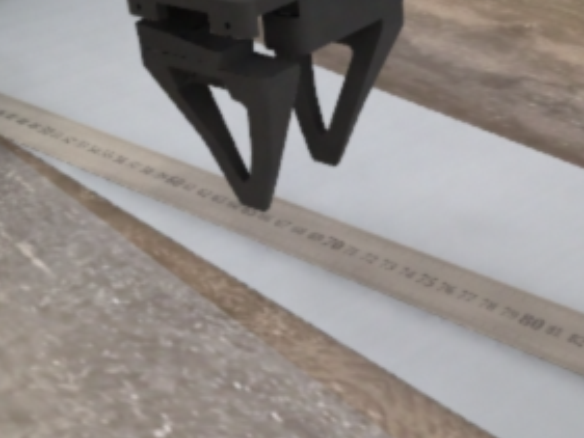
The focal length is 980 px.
Q1. How far does the camera sit from point 364,214? Give it in inches. Roughly is fine.
A1. 18in.

Q2. How far does the camera sit from point 73,144? Give it in inches. Roughly is fine.
A2. 21in.

Q3. How far does the camera sit from point 316,23? Give it in inches. Roughly is fine.
A3. 15in.

